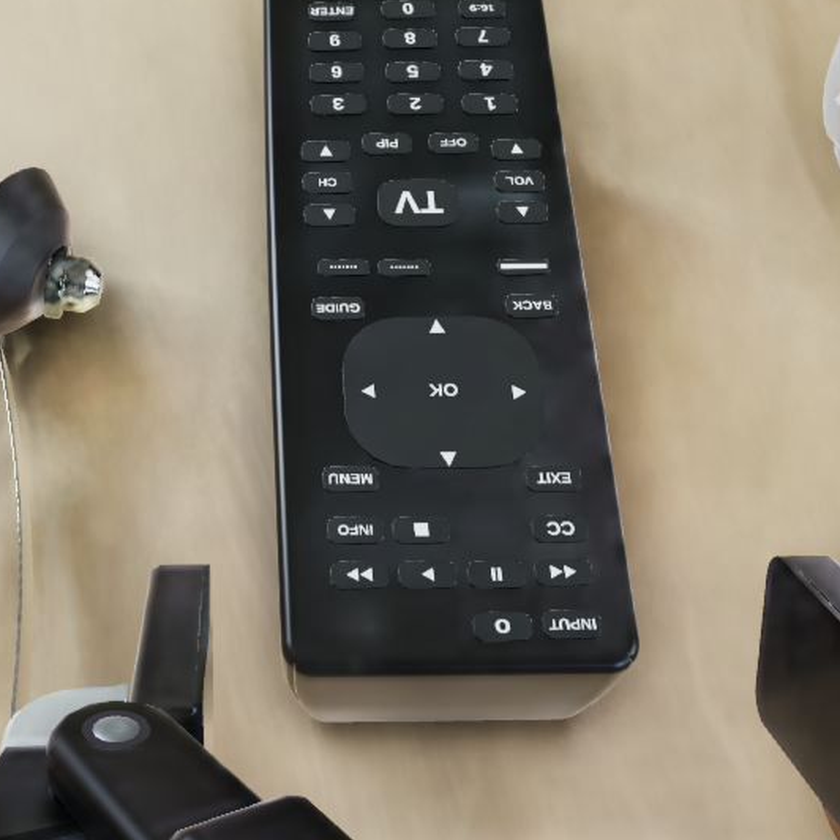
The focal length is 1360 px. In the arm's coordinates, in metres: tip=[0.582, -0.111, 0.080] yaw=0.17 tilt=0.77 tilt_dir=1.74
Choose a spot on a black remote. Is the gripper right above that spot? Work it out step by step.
Black remote: at (401, 206)
Going straight down, the gripper lands at: (417, 734)
Error right in the picture ≈ 0.001 m
Error up in the picture ≈ 0.087 m
Picture right, in the arm's axes = (cos(yaw), sin(yaw)) = (cos(0.17), sin(0.17)) = (0.986, 0.169)
Picture up, in the arm's axes = (-sin(yaw), cos(yaw)) = (-0.169, 0.986)
Move = error right × picture right + error up × picture up = 0.001 × (0.986, 0.169) + 0.087 × (-0.169, 0.986) = (-0.014, 0.086) m
New position = tip + move = (0.582, -0.111) + (-0.014, 0.086) = (0.568, -0.025) m
Length of the move = √((-0.014)² + 0.086²) = 0.087 m
Lined up (within 0.02 m)? 0.087 ≥ 0.02, so no
